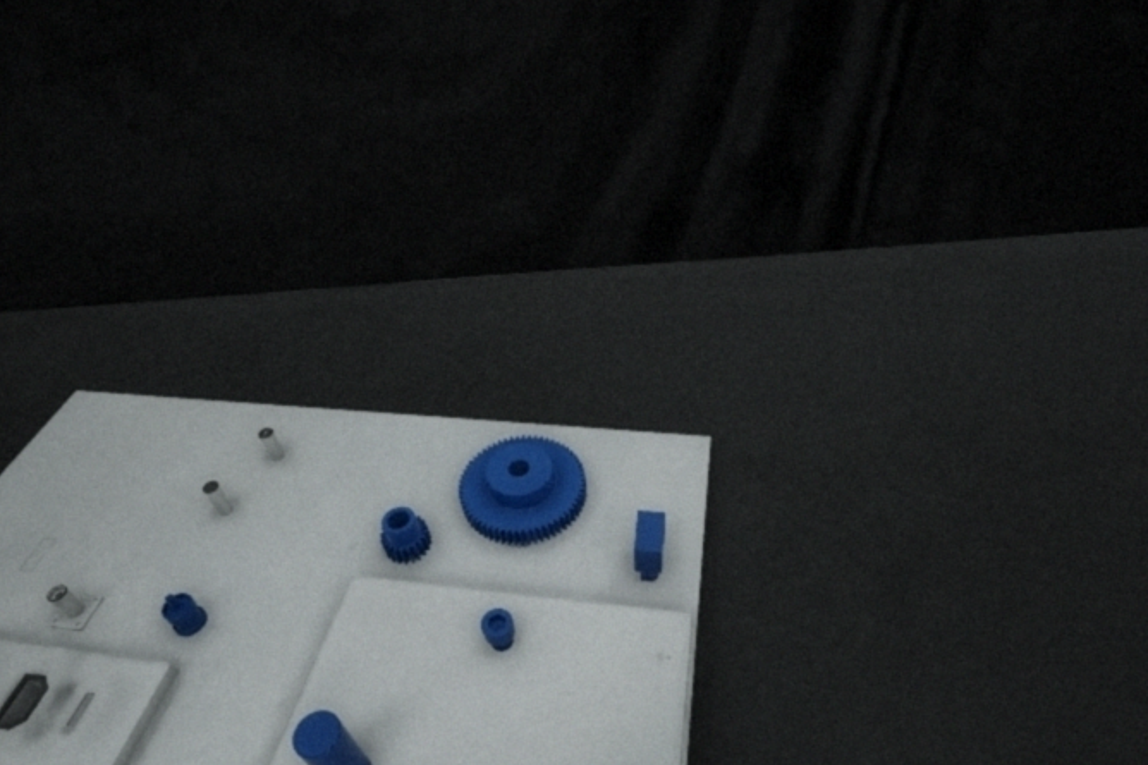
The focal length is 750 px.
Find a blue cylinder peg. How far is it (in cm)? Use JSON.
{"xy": [341, 760], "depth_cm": 25.4}
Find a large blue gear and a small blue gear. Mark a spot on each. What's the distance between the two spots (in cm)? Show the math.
Large blue gear: at (495, 499), depth ≈ 36.2 cm
Small blue gear: at (397, 538), depth ≈ 34.5 cm
Difference in the image plane ≈ 4.6 cm
Depth difference = 36.2 - 34.5 = 1.7 cm
Straight-line distance = sqrt(difference in the image plane^2 + depth difference^2) = sqrt(4.6^2 + 1.7^2) = 4.9 cm
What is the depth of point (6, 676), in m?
0.32
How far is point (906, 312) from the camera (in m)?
0.46
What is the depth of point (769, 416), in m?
0.41
